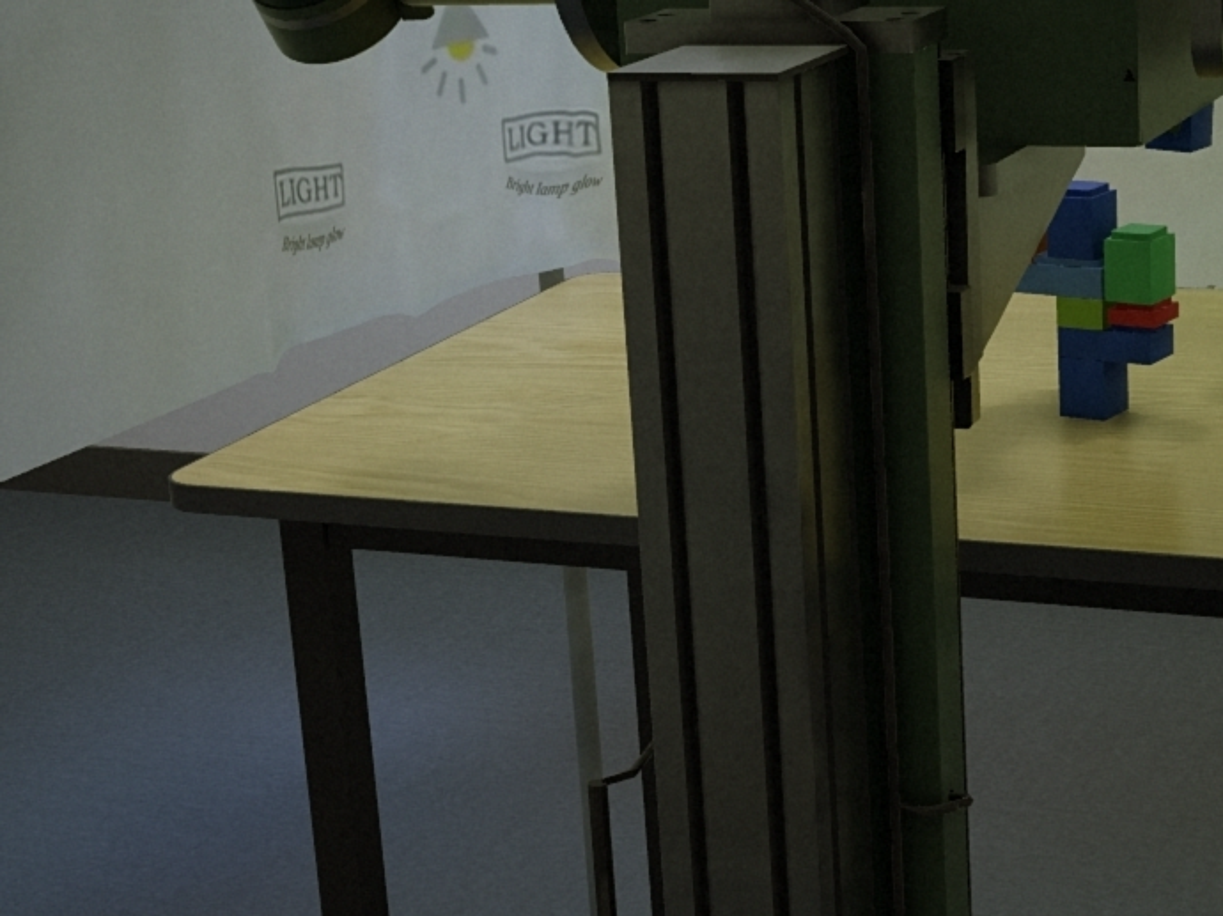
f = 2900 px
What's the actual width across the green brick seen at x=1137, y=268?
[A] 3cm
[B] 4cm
B
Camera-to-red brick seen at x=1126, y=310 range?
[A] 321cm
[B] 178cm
B
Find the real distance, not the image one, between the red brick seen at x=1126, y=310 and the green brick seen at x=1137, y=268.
3cm.
